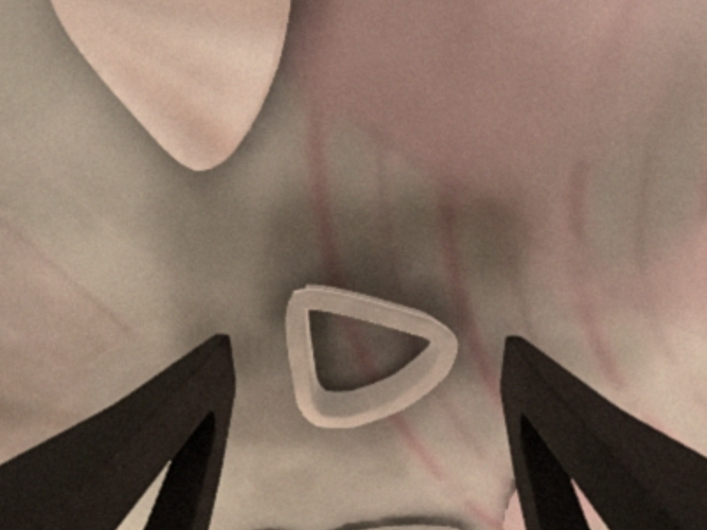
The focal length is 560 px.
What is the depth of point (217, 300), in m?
0.124
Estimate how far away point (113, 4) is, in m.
0.090
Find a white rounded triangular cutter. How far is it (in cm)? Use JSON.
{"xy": [298, 340], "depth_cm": 11.6}
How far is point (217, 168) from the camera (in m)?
0.111
